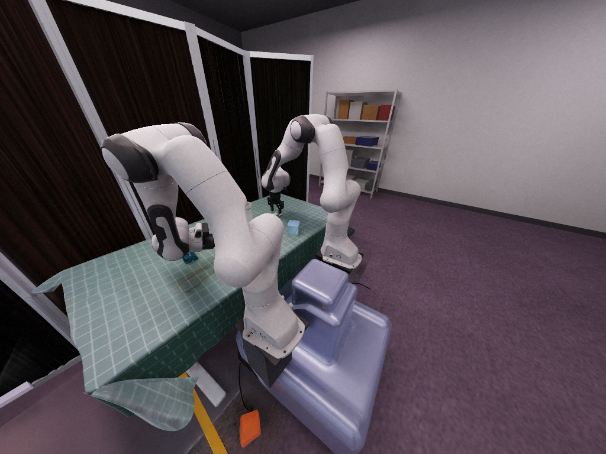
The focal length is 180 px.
The range offset of the spot at pixel x=325, y=276 beyond the spot at pixel x=122, y=171 is 0.45 m.
For the spot at pixel x=308, y=320 versus the spot at pixel x=127, y=156, closer to the camera is the spot at pixel x=127, y=156.
The estimated distance from the spot at pixel x=127, y=156 to the spot at pixel x=259, y=370 is 0.85 m.
Checking the spot at pixel x=203, y=174 against the spot at pixel x=259, y=370, the farther from the camera turns out to be the spot at pixel x=259, y=370.
Seen from the camera, the spot at pixel x=321, y=263 lies at a depth of 0.90 m.
Measured point to point, the spot at pixel x=308, y=320 and the spot at pixel x=122, y=171 are 0.79 m apart.
